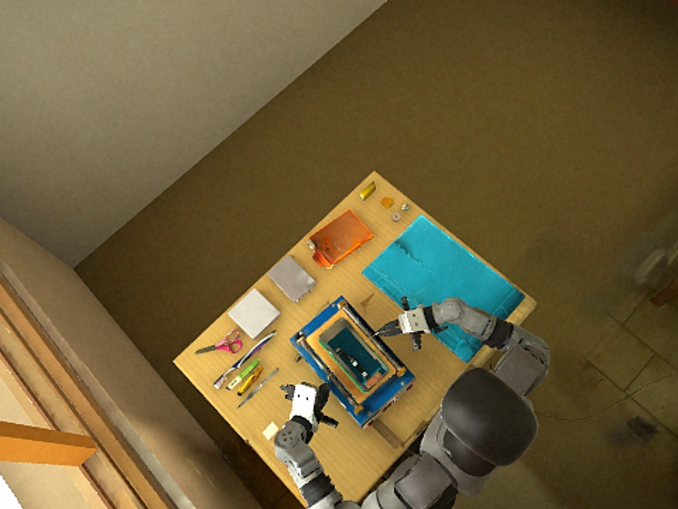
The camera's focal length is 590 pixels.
- Which lies at a shorter distance from the camera: the phone screen seen at (363,371) or the spot at (164,262)?
= phone screen seen at (363,371)
- From the camera's point of view, which is nearer: the spot at (290,120) or the orange flat package seen at (346,241)?
= orange flat package seen at (346,241)
- Is the white square box seen at (263,316) at less than 2.1 m from the camera?
= Yep.
